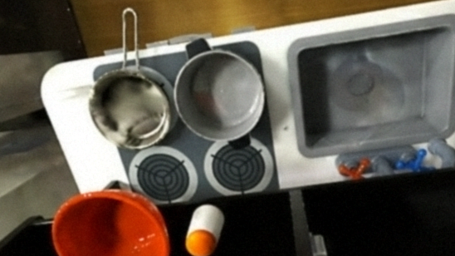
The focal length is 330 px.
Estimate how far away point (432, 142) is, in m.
0.434
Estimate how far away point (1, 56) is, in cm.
80.4
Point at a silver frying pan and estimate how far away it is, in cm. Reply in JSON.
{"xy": [139, 107], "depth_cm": 52.3}
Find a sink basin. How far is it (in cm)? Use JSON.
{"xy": [351, 80], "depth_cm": 57.2}
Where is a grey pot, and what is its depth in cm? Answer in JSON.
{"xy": [225, 91], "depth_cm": 51.1}
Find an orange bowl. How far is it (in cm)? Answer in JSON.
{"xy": [134, 246], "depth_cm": 37.0}
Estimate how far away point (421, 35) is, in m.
0.542
